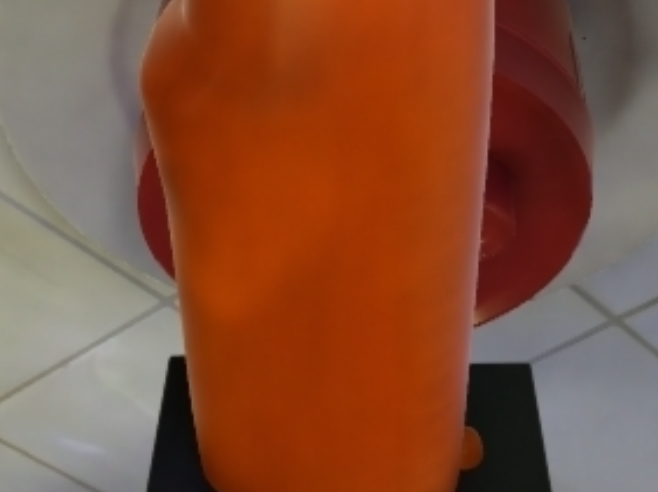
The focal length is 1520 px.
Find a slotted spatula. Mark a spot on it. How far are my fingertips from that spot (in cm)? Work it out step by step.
Where the fingertips would meet: at (340, 476), depth ~ 11.4 cm
Slotted spatula: at (276, 115), depth ~ 7.1 cm
Forward = object depth - fingertip depth = 7.1 - 11.4 = -4.3 cm
Right of the fingertips ~ -0.3 cm
Down from the fingertips ~ -2.7 cm
Total distance = sqrt(forward**2 + right**2 + down**2) = sqrt((-4.3)**2 + (-0.3)**2 + (-2.7)**2) = 5.1 cm
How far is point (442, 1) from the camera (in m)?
0.067
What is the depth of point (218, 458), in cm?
9.3
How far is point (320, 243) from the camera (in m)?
0.076
